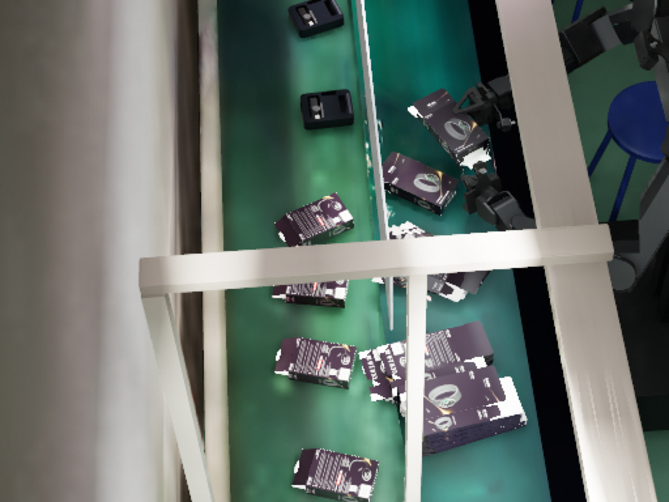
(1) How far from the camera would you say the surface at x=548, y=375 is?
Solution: 4.42 m.
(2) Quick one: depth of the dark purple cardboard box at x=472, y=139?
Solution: 3.72 m.
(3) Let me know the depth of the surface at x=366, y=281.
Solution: 3.78 m.
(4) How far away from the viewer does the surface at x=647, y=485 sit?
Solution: 2.20 m.
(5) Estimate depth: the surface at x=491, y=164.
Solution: 3.93 m.
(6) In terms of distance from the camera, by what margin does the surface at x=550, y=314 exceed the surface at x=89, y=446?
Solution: 2.26 m.
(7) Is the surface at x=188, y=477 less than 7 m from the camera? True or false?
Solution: True.
